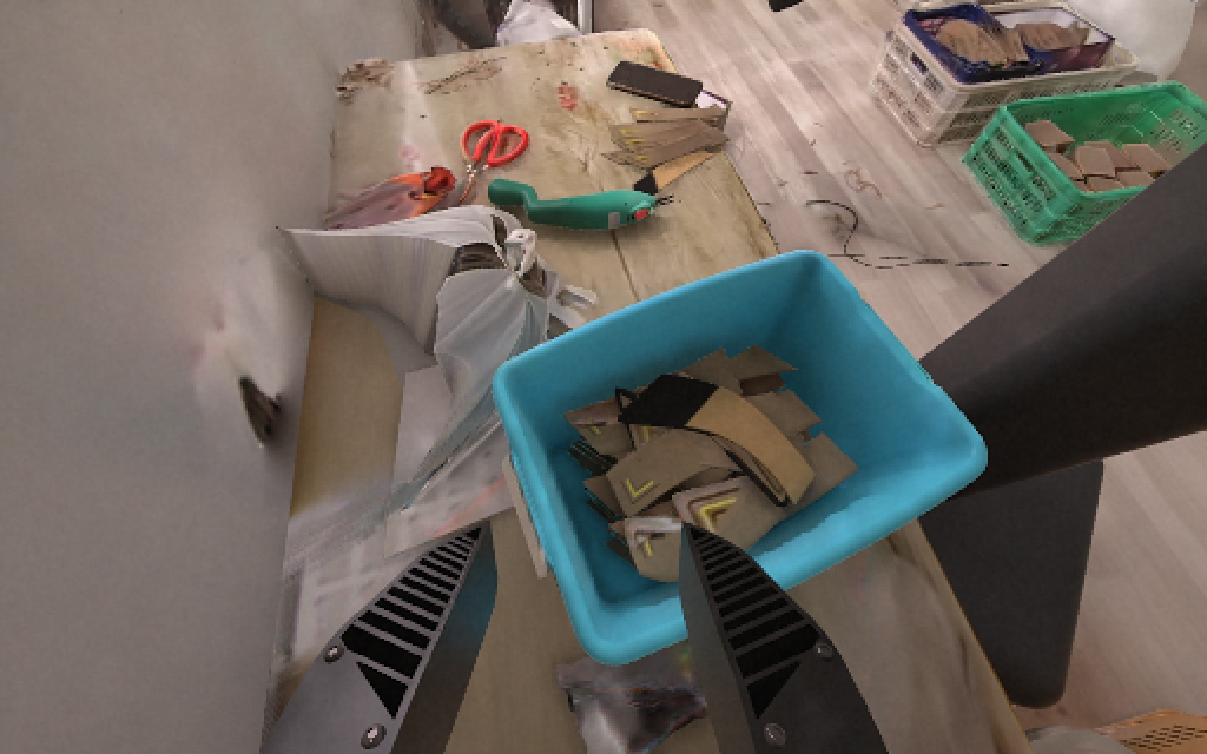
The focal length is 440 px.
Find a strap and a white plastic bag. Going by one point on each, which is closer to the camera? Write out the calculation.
Strap: at (713, 500), depth ≈ 36.5 cm
White plastic bag: at (465, 300), depth ≈ 41.4 cm
Comparison: 36.5 < 41.4
Closer to the camera: strap
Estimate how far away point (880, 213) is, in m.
1.35
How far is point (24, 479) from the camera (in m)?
0.25
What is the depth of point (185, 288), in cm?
38.1
